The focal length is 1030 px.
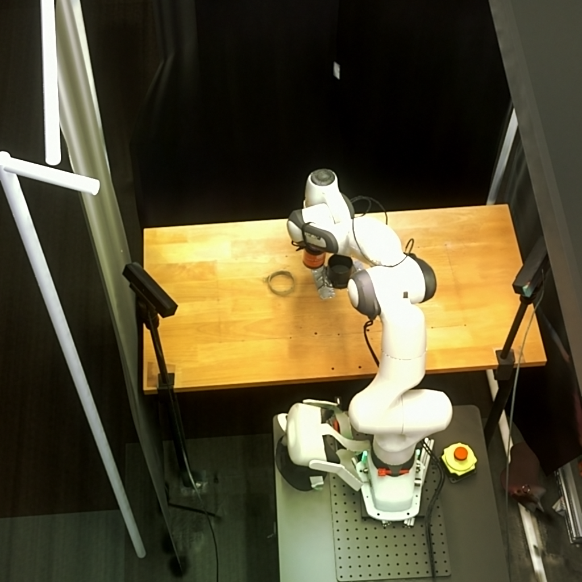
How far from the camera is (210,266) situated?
3265 millimetres

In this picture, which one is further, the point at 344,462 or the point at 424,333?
the point at 344,462

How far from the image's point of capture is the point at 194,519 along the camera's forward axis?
145.76 inches

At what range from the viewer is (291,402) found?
13.000 ft

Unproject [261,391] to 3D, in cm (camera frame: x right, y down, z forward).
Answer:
(-11.3, 38.8, 398.8)

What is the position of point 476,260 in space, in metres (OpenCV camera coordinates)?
(0.591, -0.097, 3.279)

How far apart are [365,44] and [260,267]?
76.1 centimetres

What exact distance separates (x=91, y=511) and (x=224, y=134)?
143.9cm

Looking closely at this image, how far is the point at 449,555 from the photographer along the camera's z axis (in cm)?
276.5

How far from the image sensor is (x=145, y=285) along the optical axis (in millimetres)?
2619

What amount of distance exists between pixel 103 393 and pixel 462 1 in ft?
6.575

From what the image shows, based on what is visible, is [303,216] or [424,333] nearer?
[424,333]

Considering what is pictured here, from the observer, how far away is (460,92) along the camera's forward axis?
330.7 centimetres

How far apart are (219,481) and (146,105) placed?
1.414 m

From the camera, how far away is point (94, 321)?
4.162m

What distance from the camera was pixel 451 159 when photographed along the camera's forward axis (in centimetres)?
356.7

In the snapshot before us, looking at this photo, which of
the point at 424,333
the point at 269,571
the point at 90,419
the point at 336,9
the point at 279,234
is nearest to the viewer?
the point at 424,333
